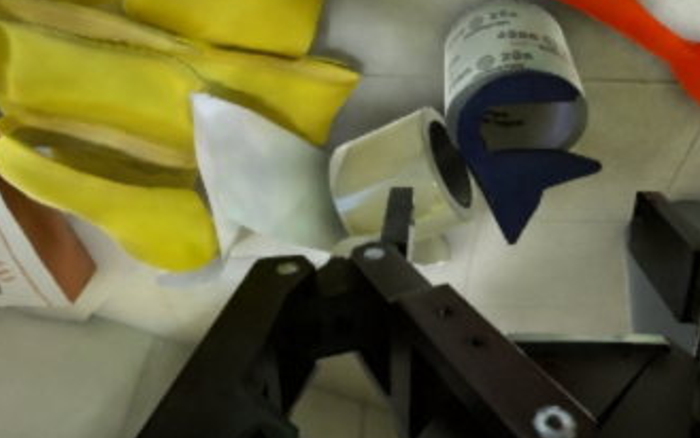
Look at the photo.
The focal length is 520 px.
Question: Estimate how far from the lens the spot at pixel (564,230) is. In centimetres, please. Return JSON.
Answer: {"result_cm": 31.5}

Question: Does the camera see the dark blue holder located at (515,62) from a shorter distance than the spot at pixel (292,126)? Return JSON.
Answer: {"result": true}

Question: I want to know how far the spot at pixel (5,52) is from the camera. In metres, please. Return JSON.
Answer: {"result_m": 0.189}

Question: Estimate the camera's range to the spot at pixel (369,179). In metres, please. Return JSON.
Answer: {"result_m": 0.228}

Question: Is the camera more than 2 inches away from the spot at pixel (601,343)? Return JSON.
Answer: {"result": true}

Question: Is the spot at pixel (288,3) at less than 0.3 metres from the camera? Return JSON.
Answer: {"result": true}

